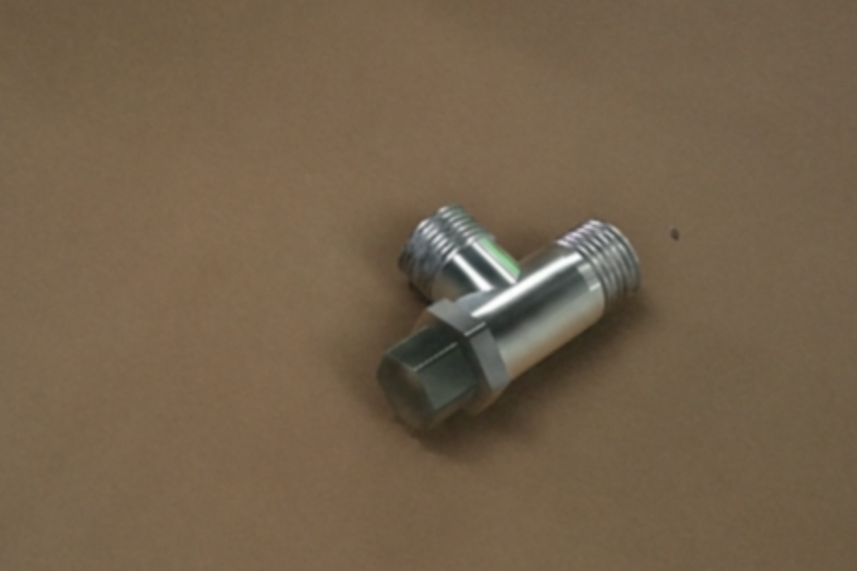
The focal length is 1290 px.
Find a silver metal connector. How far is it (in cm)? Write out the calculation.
Location: (461, 268)
Edges: (427, 217), (538, 361)
Size in the image = sqrt((538 - 427)^2 + (361 - 217)^2) = 182 px
Real size: about 3.7 cm
Distance from the camera = focal length * real size / size in the image = 1290 * 3.7 / 182 = 26.2 cm
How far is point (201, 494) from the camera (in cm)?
24.8
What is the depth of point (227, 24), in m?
0.311
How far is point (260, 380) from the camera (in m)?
0.261
